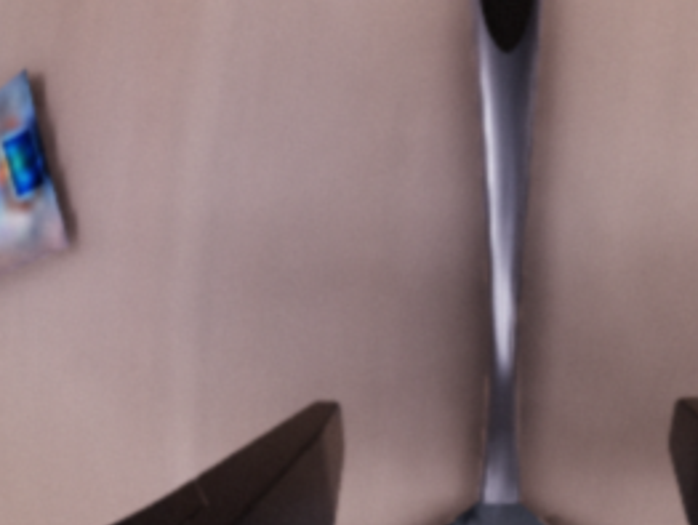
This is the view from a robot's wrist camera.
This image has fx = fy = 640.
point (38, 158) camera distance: 7 inches
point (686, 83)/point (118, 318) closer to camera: Point (686, 83)
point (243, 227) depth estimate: 7 inches
